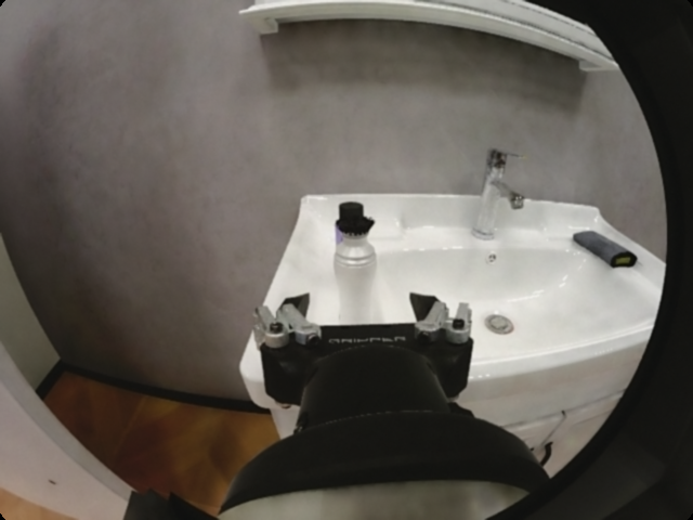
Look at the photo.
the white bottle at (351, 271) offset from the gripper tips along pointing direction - 0.029 m
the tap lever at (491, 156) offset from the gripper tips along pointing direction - 0.310 m
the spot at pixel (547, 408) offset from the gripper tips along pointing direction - 0.033 m
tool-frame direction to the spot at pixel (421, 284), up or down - down
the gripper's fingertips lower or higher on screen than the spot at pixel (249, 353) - higher
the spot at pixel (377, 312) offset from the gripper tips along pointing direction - 0.131 m
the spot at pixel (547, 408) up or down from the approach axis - down
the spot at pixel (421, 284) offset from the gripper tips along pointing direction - 0.331 m
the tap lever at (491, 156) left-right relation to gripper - right
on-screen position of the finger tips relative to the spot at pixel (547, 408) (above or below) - above
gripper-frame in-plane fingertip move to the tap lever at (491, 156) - right by 0.267 m and up by 0.177 m
